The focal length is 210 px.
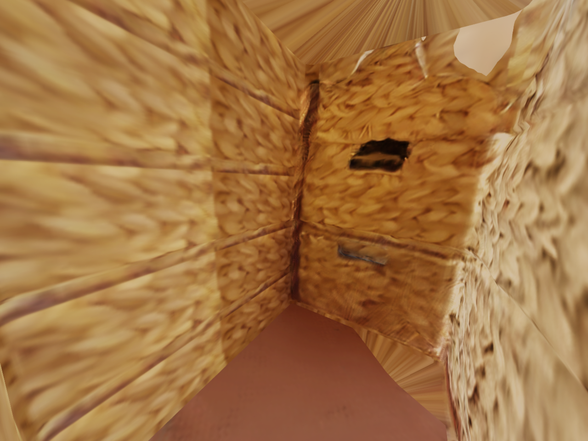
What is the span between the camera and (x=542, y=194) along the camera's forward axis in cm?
12.7

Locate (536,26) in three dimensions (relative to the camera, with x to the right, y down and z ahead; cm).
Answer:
(23.4, -18.7, 19.8)

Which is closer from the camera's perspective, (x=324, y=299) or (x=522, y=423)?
(x=522, y=423)

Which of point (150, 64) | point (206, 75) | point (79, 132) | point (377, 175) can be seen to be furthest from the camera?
point (377, 175)

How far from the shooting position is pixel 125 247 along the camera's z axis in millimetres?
157

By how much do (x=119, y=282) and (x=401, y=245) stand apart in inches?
12.45

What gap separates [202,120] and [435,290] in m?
0.349

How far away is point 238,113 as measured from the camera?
232 millimetres

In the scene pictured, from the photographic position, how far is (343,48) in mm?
259

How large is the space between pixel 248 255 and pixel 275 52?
0.898 feet

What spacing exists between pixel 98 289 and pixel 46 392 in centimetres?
6.5

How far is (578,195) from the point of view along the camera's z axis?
100mm

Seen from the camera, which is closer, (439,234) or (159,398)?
(159,398)

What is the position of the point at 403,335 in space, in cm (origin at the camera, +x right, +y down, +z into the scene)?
(16.6, 17.4, 31.2)

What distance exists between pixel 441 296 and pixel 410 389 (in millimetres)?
121

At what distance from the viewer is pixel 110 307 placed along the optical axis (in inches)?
6.18

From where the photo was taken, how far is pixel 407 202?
27.3 centimetres

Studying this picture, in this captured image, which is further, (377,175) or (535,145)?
(377,175)

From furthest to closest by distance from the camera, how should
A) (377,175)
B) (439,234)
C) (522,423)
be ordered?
(377,175), (439,234), (522,423)

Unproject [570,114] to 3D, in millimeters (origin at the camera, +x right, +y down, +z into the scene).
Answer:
(165, -63, 123)

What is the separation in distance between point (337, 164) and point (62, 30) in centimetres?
28.4

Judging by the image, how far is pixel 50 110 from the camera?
0.119 m

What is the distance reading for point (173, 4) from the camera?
0.162 meters
